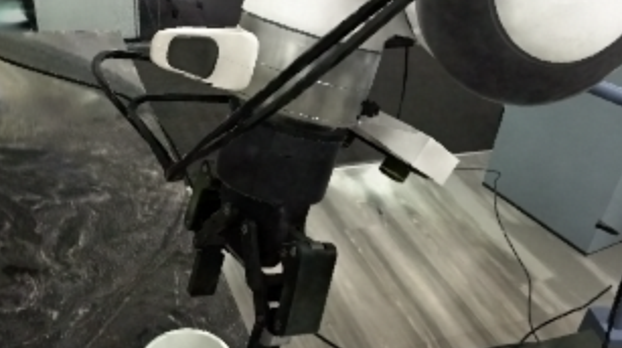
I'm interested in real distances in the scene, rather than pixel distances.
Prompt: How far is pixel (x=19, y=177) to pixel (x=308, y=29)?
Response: 27.9 inches.

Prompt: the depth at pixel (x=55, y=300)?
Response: 27.6 inches.

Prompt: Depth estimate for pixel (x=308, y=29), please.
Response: 13.5 inches.

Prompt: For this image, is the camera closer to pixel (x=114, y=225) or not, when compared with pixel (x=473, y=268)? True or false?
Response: True.

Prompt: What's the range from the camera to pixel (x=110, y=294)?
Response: 28.3 inches.

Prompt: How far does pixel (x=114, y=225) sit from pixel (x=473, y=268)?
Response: 65.8 inches.

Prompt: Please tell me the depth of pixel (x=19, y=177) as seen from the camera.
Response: 35.7 inches.

